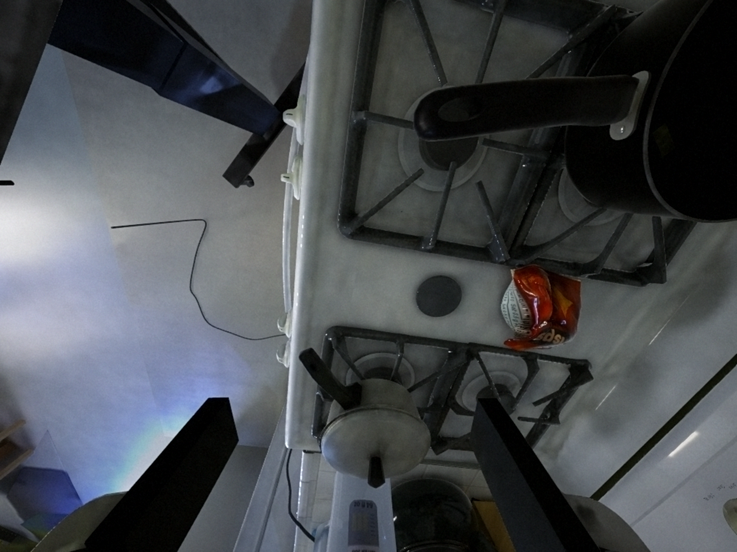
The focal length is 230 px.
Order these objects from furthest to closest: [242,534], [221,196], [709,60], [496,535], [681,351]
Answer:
[221,196] > [242,534] > [496,535] > [681,351] > [709,60]

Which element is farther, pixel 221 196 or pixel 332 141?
pixel 221 196

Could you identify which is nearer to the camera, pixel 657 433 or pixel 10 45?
pixel 10 45

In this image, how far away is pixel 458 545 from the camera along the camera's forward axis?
1.404 feet

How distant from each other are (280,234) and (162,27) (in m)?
0.871

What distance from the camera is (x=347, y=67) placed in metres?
0.233

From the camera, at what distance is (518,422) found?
0.482 m

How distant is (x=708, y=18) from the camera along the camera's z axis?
0.658 ft

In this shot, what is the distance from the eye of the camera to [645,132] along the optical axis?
0.163 meters

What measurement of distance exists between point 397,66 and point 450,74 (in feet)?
0.201

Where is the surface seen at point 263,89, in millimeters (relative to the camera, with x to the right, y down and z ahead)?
(-453, -803, 974)

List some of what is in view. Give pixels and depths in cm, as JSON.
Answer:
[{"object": "silver lidded cookware", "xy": [398, 445], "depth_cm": 30.5}, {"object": "stove grate", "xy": [332, 337], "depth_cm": 34.5}]

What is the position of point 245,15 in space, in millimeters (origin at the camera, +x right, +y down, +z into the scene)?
(-482, -1018, 884)

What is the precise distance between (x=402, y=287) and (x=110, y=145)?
1576 millimetres

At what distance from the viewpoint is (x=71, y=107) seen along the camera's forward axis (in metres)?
0.999

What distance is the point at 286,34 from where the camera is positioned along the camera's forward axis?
35.67 inches

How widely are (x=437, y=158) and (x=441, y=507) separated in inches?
24.20

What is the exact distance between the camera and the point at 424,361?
0.421 m
